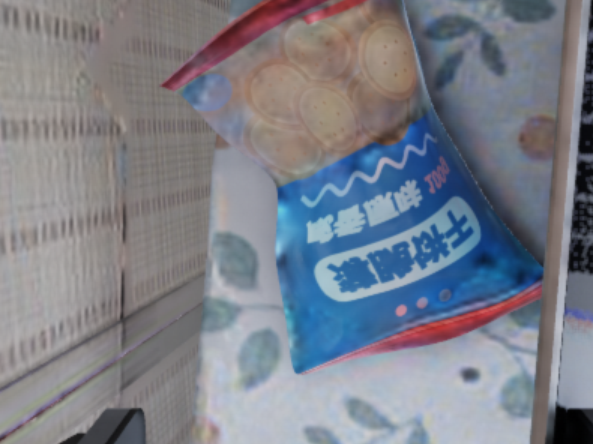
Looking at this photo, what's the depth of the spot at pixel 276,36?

12.6 inches.

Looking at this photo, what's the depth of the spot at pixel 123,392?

21.7 inches.

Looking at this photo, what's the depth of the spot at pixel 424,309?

12.6 inches.

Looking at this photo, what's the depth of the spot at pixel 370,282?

12.1 inches.

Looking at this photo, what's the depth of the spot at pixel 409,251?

11.9 inches.

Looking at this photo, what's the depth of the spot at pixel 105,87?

20.8 inches.

